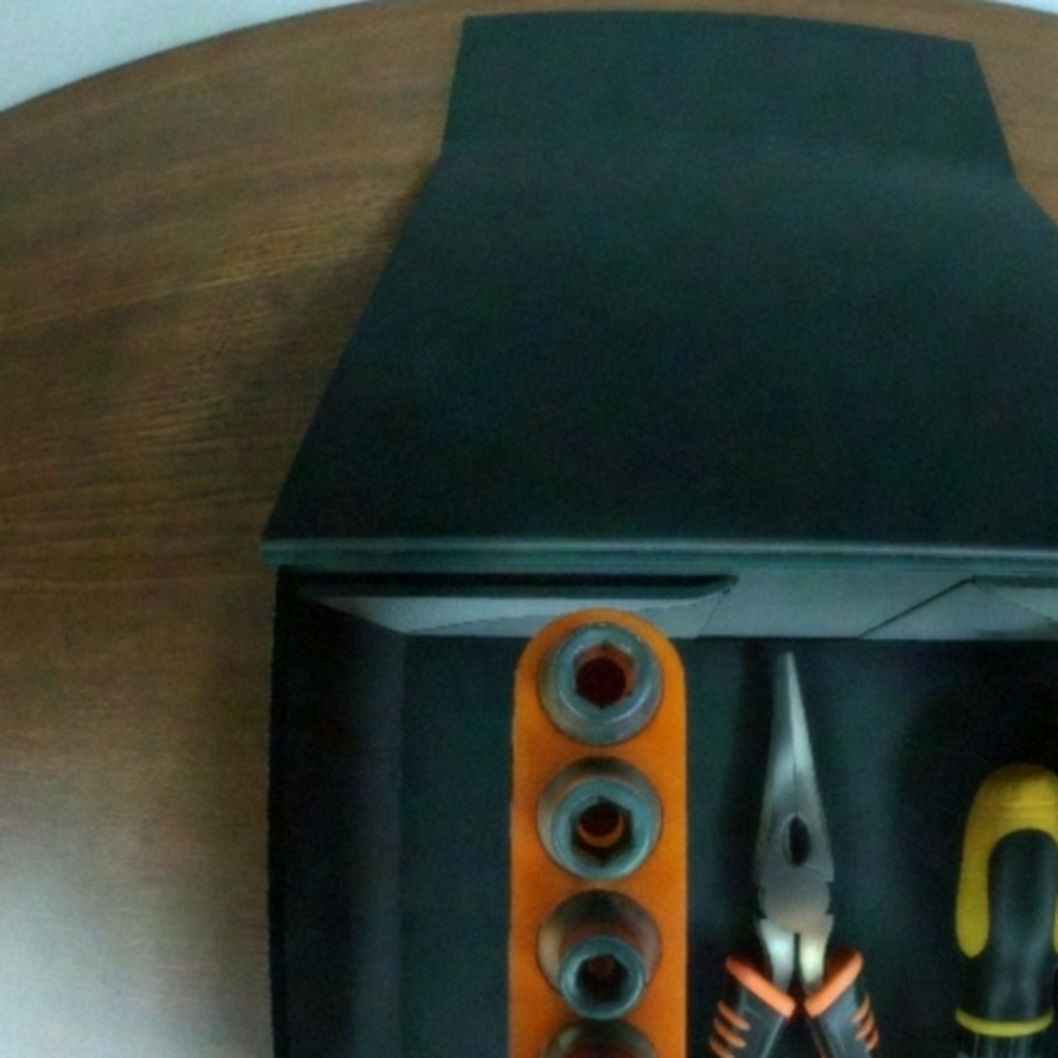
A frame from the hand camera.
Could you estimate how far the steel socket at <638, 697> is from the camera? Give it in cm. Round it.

It's roughly 7 cm from the lens.

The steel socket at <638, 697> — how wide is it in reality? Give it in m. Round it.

I'd put it at 0.01 m.

